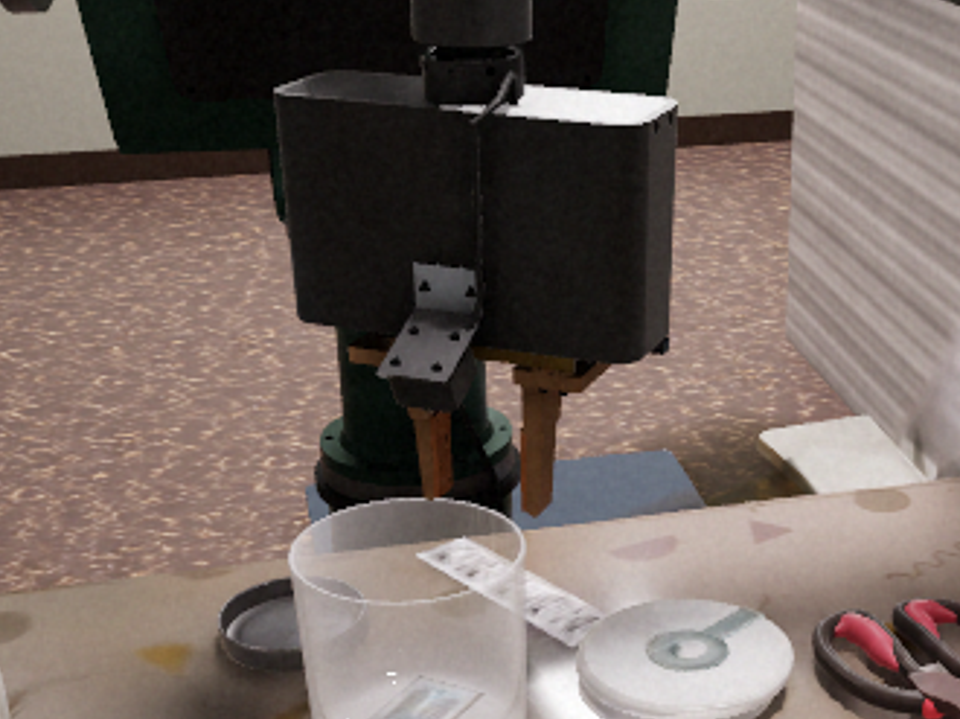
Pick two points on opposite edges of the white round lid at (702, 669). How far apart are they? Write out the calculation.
Actual size ≈ 9.7 cm
Edges: (576, 669), (790, 669)
Size in pixels = 790 - 576 = 214 px
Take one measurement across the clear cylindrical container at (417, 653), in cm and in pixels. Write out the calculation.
Actual size ≈ 9.3 cm
Edges: (300, 643), (526, 643)
Size in pixels = 526 - 300 = 226 px
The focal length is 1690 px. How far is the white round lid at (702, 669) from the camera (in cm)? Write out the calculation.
Depth = focal length × actual size / size in pixels = 1690 × 9.7 / 214 = 76.6 cm
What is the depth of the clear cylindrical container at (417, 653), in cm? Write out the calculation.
Depth = focal length × actual size / size in pixels = 1690 × 9.3 / 226 = 69.5 cm
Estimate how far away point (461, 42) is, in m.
0.577
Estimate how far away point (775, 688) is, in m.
0.750
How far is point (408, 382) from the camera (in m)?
0.591
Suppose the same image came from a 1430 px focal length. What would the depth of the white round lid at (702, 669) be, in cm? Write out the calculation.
Depth = focal length × actual size / size in pixels = 1430 × 9.7 / 214 = 64.8 cm
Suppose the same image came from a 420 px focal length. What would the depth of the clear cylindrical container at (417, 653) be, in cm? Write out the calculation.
Depth = focal length × actual size / size in pixels = 420 × 9.3 / 226 = 17.3 cm
